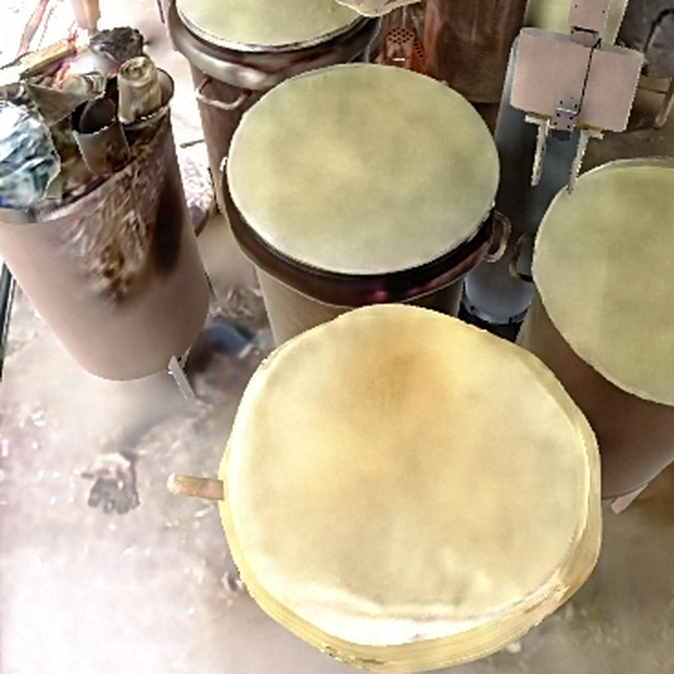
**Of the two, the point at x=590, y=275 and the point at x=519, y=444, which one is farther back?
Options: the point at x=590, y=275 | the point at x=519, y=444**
the point at x=590, y=275

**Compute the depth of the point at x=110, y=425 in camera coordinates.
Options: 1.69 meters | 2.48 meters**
1.69 meters

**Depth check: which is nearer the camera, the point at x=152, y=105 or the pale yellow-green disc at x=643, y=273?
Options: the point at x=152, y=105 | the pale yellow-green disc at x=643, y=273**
the pale yellow-green disc at x=643, y=273

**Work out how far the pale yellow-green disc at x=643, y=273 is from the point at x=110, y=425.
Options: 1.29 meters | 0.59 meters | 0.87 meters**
1.29 meters

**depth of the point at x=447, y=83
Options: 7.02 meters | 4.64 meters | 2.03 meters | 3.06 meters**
2.03 meters

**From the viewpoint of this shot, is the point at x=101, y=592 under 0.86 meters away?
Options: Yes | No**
No

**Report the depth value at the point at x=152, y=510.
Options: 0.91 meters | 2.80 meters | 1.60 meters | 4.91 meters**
1.60 meters

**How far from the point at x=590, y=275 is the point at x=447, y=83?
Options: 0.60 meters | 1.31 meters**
1.31 meters

